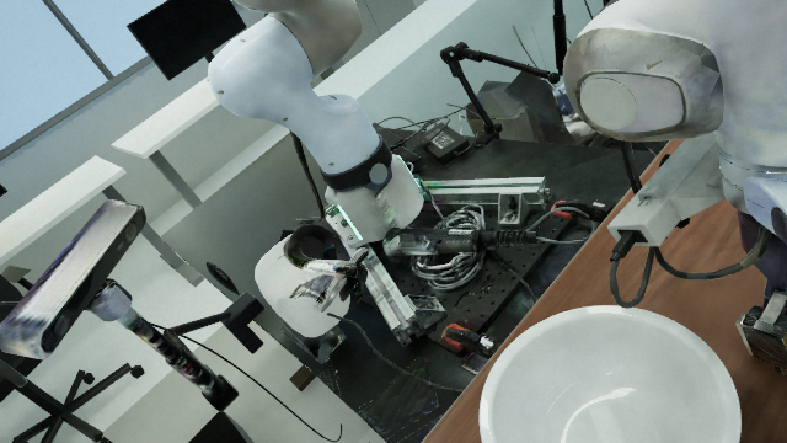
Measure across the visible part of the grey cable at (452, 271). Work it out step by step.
Actual span ≈ 10.1 cm
Endpoints: (414, 274), (479, 269)
Apparent span = √((479 - 414)² + (274 - 269)²) = 65 px
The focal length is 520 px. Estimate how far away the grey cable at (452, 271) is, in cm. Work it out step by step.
Distance from the camera = focal length · actual span / apparent span = 520 · 10.1 / 65 = 80.8 cm
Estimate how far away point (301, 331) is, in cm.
75.1
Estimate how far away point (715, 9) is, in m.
0.282
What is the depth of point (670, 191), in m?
0.391
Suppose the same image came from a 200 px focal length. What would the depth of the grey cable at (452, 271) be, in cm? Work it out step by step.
Distance from the camera = focal length · actual span / apparent span = 200 · 10.1 / 65 = 31.1 cm
